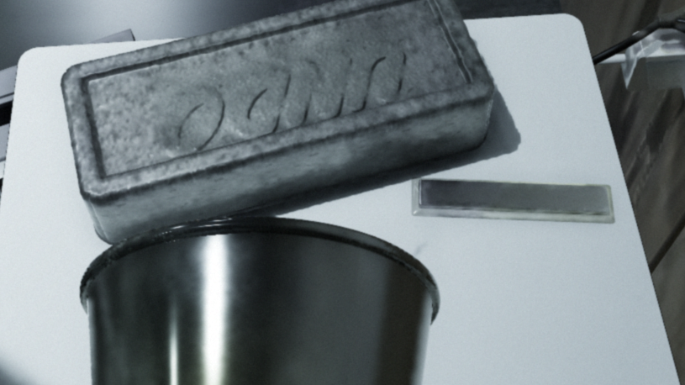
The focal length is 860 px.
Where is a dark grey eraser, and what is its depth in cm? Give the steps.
Pixel: (161, 143)
Edges: (73, 159), (481, 59)
Apparent size = √((481 − 73)² + (159 − 59)²) = 420 px
Physical size ≈ 12.6 cm
Distance from the camera = focal length × physical size ÷ apparent size = 860 × 12.6 ÷ 420 = 25.8 cm
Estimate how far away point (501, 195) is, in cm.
26.9
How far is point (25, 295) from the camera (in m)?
0.260
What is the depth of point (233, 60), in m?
0.268
